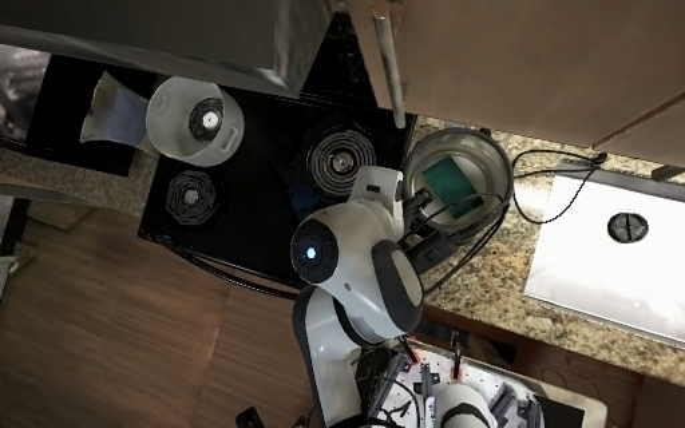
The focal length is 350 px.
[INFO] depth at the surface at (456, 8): 23.4 cm
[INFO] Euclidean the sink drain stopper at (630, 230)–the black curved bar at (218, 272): 123.7 cm
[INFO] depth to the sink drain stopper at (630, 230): 100.5 cm
